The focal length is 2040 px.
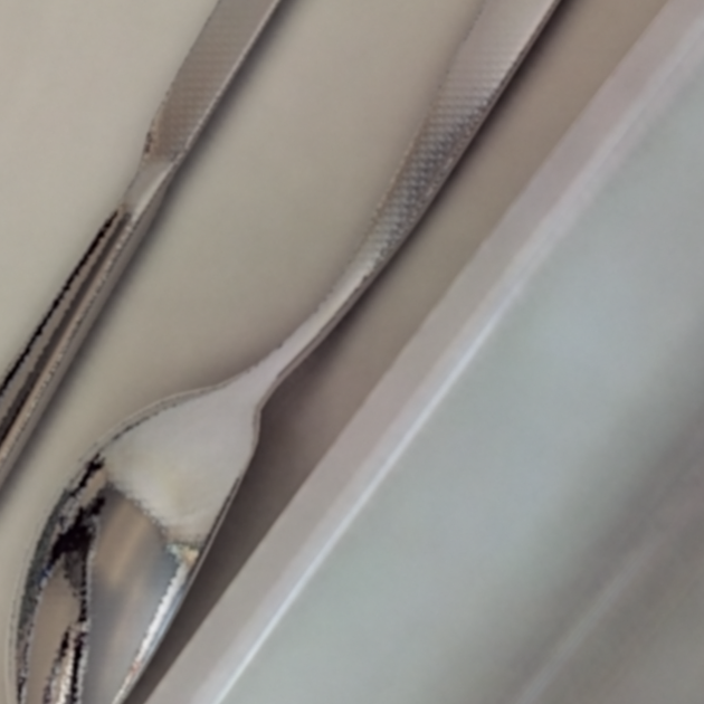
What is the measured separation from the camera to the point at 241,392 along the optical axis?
34.8 cm

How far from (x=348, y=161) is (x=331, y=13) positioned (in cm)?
3.9

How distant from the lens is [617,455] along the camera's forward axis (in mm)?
283

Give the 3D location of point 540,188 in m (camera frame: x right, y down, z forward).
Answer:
(0.024, -0.021, 0.265)

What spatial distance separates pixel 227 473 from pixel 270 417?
2.8 cm

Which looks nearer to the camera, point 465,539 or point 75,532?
point 465,539

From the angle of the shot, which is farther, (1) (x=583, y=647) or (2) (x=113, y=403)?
(2) (x=113, y=403)

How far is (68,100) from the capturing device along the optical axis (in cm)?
44.2

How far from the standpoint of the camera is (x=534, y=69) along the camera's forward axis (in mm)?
361

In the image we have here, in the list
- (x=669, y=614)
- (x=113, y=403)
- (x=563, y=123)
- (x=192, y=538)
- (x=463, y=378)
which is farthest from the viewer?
(x=113, y=403)

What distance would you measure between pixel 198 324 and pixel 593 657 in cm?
12.1

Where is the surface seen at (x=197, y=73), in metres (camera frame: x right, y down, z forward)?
(-0.031, -0.056, 0.412)

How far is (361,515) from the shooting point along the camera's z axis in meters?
0.26

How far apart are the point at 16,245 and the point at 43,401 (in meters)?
0.05

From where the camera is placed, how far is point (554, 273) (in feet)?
0.86

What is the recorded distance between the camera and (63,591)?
33.5 centimetres

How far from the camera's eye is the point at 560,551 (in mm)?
286
